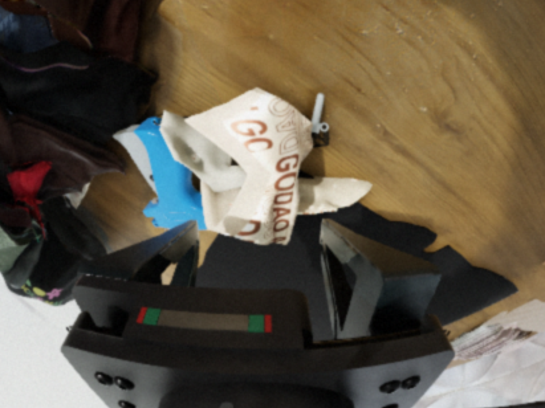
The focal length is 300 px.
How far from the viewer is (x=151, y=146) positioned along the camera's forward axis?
9.01 inches

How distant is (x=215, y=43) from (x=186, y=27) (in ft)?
0.083

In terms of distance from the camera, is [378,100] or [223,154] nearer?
[378,100]

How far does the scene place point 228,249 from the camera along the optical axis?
33.9 cm

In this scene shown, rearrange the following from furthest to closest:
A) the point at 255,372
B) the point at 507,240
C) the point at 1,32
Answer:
the point at 507,240
the point at 1,32
the point at 255,372

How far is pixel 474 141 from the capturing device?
0.186 meters

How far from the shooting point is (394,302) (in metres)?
0.087

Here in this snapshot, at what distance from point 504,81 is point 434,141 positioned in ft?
0.231

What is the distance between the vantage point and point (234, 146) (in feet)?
0.577

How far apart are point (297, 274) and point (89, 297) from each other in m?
0.283

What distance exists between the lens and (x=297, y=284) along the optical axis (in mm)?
356

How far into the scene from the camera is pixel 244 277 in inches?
14.73

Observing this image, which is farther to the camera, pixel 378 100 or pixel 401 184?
pixel 401 184

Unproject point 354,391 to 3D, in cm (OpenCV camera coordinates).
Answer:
(2.1, 4.9, 6.5)

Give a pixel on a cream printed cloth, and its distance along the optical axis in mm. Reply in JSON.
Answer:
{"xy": [247, 190], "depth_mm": 183}

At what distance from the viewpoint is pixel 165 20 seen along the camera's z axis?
177mm

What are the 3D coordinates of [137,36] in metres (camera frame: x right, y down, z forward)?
(-0.106, -0.127, 0.189)

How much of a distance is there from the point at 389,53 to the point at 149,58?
7.00 inches
